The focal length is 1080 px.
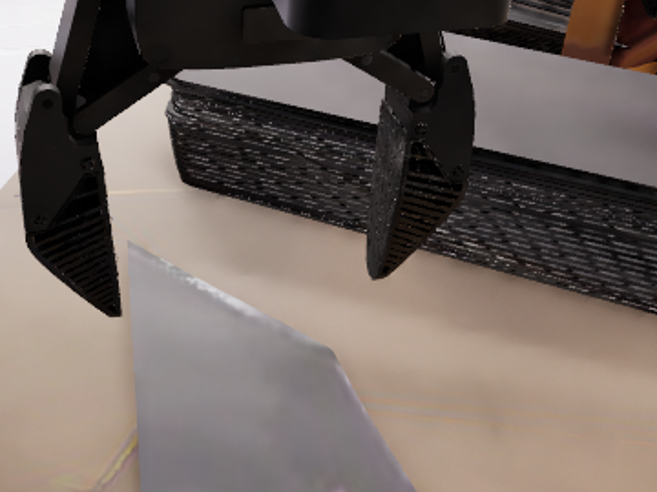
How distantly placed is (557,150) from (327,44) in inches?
8.33

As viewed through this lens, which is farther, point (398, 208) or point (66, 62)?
point (398, 208)

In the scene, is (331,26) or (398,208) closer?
(331,26)

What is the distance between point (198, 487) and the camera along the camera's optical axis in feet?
1.281

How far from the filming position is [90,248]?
35.2 centimetres

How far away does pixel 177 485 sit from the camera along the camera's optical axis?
15.38 inches

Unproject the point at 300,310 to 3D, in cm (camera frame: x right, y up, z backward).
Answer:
(-1.2, -2.9, -47.9)

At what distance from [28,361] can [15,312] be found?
33 millimetres

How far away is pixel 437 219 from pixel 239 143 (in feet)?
0.561

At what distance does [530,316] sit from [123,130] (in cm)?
25.0

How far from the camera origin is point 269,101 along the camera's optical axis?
20.38 inches

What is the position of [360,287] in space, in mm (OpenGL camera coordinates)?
(15, -19, -495)

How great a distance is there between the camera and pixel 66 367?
0.443 meters

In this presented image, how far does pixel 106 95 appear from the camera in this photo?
31.9 centimetres

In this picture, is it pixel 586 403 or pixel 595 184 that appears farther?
pixel 595 184

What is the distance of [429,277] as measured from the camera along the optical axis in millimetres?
504

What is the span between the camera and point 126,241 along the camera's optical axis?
20.25 inches

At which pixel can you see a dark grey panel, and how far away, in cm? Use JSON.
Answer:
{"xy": [646, 153], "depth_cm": 50.0}
